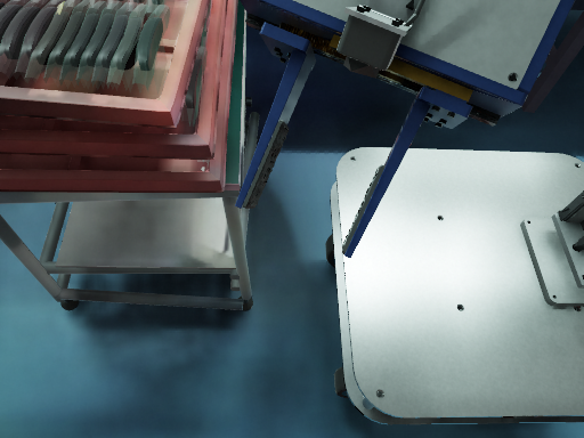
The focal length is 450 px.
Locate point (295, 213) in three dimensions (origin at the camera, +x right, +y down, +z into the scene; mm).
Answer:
(11, -14, 1253)

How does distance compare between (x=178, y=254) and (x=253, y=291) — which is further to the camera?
(x=253, y=291)

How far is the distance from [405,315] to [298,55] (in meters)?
0.59

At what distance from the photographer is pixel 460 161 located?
92.0 centimetres

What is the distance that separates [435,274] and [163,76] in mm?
543

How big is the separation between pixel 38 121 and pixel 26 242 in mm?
665

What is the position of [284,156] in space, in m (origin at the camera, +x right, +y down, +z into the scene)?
(-0.023, -0.189, 1.357)

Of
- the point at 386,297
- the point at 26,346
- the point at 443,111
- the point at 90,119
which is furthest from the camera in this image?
the point at 26,346

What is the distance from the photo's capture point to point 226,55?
78.0 centimetres

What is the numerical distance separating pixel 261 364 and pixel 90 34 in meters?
0.77

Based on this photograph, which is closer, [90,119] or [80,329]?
[90,119]

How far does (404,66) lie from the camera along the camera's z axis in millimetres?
221

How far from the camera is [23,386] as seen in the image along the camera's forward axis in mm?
974

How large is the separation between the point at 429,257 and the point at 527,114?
1.01 metres

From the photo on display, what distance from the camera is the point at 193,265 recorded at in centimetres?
94.5

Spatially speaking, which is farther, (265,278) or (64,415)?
(265,278)

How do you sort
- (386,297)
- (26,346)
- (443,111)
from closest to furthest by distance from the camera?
(443,111) → (386,297) → (26,346)

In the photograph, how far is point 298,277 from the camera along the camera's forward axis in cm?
115.2

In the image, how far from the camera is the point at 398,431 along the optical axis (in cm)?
97.8

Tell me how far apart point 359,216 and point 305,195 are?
1.06 meters

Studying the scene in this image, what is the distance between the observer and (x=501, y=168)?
91.9cm

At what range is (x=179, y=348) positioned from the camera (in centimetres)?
103.9

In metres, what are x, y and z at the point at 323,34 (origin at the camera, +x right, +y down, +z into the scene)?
(0.017, -0.097, 0.234)
